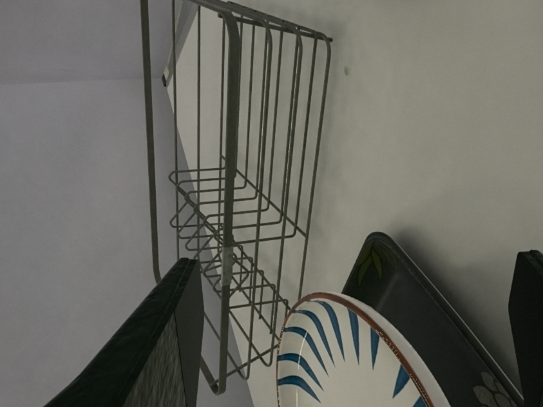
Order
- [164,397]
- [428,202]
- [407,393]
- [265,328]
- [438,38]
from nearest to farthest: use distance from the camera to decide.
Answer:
[164,397] → [407,393] → [438,38] → [428,202] → [265,328]

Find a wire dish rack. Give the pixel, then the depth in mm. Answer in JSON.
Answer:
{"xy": [225, 275], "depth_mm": 453}

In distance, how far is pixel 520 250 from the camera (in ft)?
0.968

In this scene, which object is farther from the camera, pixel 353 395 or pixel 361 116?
pixel 361 116

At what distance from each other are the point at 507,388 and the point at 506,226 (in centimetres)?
9.9

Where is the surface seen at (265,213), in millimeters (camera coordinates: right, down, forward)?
(-6, 12, 617)

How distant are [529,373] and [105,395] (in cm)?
6.0

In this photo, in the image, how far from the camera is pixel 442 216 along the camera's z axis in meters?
0.349

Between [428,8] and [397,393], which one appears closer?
[397,393]

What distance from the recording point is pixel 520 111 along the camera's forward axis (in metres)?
0.279

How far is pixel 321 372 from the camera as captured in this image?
0.336 meters

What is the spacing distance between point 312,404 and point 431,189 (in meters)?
0.180

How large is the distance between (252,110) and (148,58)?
13.2 centimetres

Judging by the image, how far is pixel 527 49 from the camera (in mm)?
269

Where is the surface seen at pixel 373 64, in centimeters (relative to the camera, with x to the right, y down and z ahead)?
(8.4, -11.4, 38.9)

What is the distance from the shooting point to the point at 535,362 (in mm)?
69

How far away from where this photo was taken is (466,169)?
0.323m

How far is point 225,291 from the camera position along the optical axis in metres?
0.463
